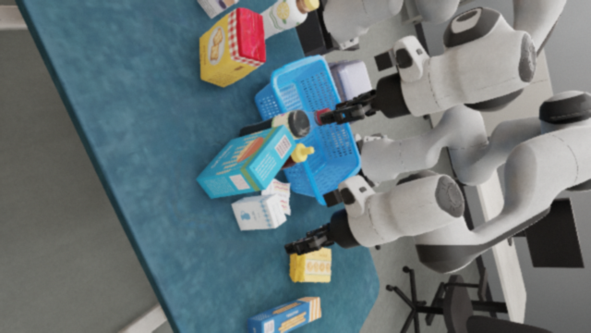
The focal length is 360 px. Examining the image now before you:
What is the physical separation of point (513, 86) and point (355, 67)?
0.846 meters

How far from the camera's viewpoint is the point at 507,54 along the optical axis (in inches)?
19.51

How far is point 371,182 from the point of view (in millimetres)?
1291

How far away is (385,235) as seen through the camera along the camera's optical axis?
0.615 meters

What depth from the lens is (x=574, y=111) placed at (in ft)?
2.402

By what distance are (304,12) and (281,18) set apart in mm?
53

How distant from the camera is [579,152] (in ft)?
2.137

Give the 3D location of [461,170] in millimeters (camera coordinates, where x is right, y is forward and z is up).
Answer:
(497, 1093, -12)

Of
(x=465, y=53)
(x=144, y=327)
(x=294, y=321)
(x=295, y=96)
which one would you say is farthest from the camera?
(x=144, y=327)

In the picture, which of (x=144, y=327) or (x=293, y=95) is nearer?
(x=293, y=95)

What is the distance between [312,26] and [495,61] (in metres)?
0.840

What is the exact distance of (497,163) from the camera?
1.016m

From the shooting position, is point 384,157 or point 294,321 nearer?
point 294,321

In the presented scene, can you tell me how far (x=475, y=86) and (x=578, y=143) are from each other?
293mm

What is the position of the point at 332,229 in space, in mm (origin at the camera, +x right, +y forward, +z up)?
(69, 675, -117)

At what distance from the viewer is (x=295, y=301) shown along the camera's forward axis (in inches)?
35.88

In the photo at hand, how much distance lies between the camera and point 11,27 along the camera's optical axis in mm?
1143
